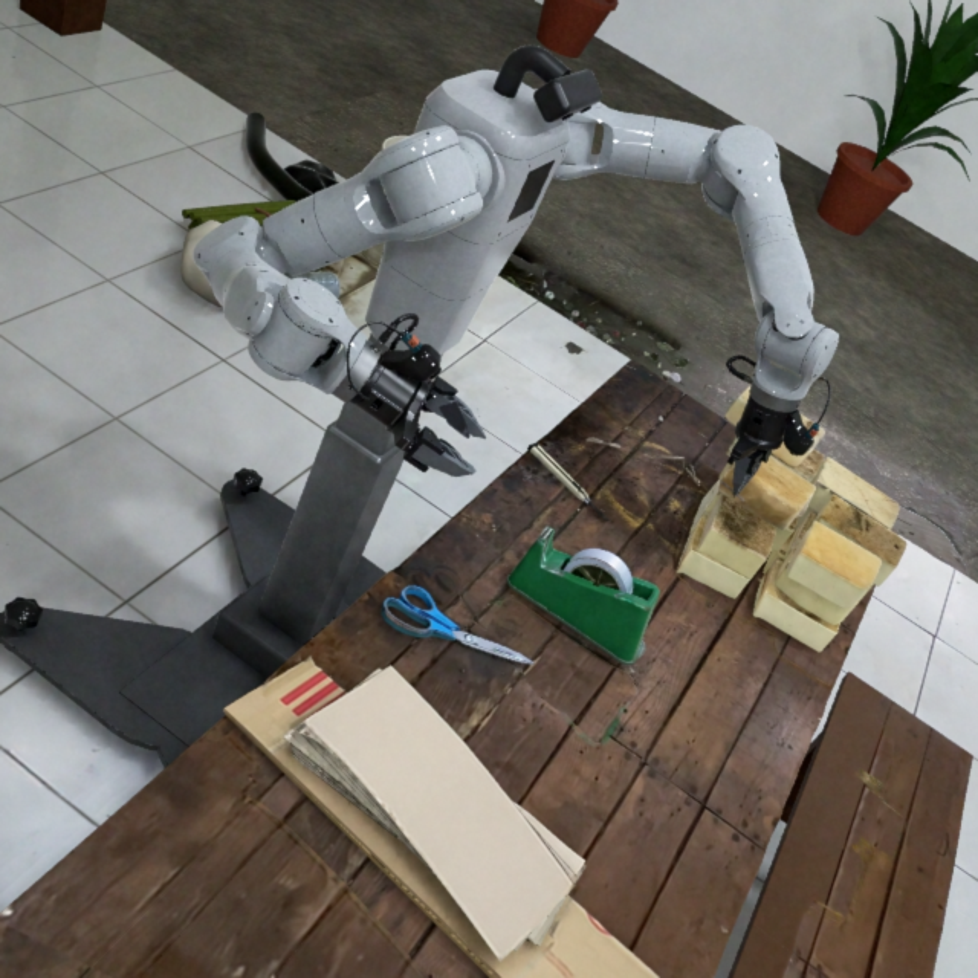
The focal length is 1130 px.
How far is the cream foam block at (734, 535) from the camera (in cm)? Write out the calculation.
Physical size ≈ 11.6 cm
Endpoints: (706, 520), (769, 554)
Size in pixels = sqrt((769 - 706)^2 + (554 - 520)^2) = 72 px
Depth = focal length * physical size / size in pixels = 1130 * 11.6 / 72 = 182.1 cm
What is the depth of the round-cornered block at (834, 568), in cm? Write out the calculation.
Physical size ≈ 11.9 cm
Endpoints: (797, 546), (869, 588)
Size in pixels = sqrt((869 - 797)^2 + (588 - 546)^2) = 83 px
Depth = focal length * physical size / size in pixels = 1130 * 11.9 / 83 = 162.0 cm
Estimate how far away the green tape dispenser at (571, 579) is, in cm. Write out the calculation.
Physical size ≈ 19.4 cm
Endpoints: (527, 550), (646, 629)
Size in pixels = sqrt((646 - 527)^2 + (629 - 550)^2) = 143 px
Depth = focal length * physical size / size in pixels = 1130 * 19.4 / 143 = 153.3 cm
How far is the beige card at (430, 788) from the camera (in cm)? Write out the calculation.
Physical size ≈ 32.1 cm
Endpoints: (350, 690), (540, 922)
Size in pixels = sqrt((540 - 350)^2 + (922 - 690)^2) = 300 px
Depth = focal length * physical size / size in pixels = 1130 * 32.1 / 300 = 120.9 cm
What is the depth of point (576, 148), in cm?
173.9
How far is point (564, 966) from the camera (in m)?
1.183
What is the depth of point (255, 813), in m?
1.191
